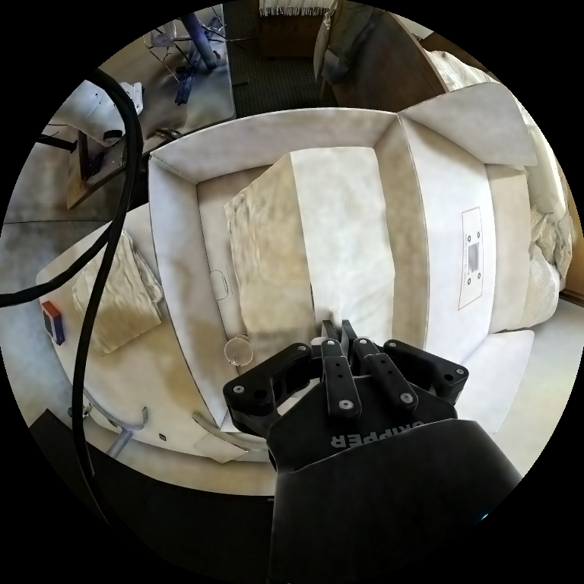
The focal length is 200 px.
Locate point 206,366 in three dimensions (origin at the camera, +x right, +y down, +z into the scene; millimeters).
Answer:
(-124, 107, 266)

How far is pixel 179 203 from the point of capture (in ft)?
0.796

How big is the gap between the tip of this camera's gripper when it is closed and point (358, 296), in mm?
43

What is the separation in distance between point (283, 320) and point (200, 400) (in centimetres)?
37.7

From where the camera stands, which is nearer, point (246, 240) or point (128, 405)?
point (246, 240)

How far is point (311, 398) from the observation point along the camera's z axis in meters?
0.079

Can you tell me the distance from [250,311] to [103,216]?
1.524 metres

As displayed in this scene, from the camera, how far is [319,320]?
0.169 m

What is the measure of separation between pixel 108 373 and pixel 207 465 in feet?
1.418

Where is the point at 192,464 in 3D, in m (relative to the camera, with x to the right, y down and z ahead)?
(-0.339, 0.583, 0.459)

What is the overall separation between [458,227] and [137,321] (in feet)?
1.882

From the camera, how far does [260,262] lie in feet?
0.648

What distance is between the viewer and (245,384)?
0.277 feet

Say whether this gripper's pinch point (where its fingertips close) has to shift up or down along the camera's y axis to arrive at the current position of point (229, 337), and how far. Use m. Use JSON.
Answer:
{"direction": "down", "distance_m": 0.050}

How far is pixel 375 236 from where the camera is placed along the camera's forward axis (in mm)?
191

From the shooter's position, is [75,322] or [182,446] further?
[182,446]

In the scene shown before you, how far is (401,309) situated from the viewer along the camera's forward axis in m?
0.275

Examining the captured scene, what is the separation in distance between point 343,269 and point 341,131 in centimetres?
18.9

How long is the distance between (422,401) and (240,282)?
0.677ft

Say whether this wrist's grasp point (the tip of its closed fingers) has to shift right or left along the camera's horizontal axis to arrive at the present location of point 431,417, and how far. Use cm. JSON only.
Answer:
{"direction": "right", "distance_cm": 2.0}

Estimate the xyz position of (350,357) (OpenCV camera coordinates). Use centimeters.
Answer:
(4.0, 4.5, 13.2)

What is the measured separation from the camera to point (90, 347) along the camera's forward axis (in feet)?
1.285

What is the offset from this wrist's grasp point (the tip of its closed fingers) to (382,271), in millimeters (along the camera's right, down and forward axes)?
(57, -54, 29)

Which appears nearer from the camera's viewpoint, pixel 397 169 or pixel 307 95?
pixel 397 169

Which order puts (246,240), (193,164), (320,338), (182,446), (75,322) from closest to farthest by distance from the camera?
(320,338)
(246,240)
(193,164)
(75,322)
(182,446)

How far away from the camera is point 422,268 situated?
0.667 feet

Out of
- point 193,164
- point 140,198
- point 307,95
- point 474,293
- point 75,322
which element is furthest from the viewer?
point 140,198
